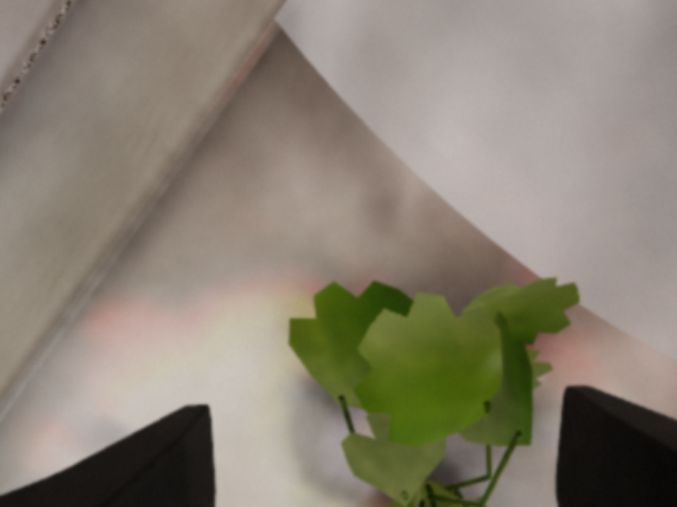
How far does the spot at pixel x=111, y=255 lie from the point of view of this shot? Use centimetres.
Maybe 13.5 centimetres.
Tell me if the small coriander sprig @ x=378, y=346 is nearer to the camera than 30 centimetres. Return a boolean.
true
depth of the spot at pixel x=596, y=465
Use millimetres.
I'd estimate 93 millimetres.
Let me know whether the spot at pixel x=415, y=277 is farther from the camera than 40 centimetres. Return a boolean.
false
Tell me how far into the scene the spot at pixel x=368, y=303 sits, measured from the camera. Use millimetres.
The depth is 133 millimetres.
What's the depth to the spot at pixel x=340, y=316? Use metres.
Close to 0.134 metres.
